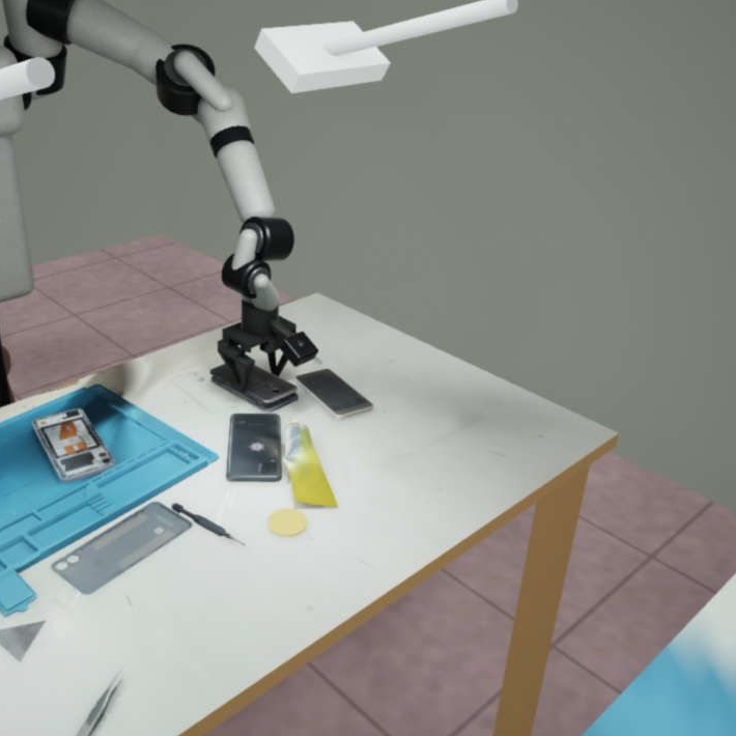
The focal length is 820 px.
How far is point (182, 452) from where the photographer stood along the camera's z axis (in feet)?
3.819

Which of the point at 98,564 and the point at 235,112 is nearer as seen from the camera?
the point at 98,564

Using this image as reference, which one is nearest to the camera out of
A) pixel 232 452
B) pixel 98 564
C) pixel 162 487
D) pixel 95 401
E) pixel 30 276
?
pixel 98 564

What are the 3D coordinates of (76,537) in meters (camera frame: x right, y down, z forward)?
(-0.360, 0.208, 0.989)

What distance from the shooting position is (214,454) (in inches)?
45.77

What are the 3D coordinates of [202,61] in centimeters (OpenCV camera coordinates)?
(-24.9, -45.8, 120.3)

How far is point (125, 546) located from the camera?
987 millimetres

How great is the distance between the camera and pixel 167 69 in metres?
1.186

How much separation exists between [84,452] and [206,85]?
21.98 inches

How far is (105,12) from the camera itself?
3.880 feet

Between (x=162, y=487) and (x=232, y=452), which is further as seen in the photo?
(x=232, y=452)

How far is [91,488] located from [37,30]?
695mm

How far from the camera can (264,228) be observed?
115.5 centimetres

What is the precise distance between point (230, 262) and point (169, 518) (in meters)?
0.375

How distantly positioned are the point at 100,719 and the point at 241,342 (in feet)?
1.914

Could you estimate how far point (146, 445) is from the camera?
1174 millimetres

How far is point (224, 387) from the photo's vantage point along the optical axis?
1.324m
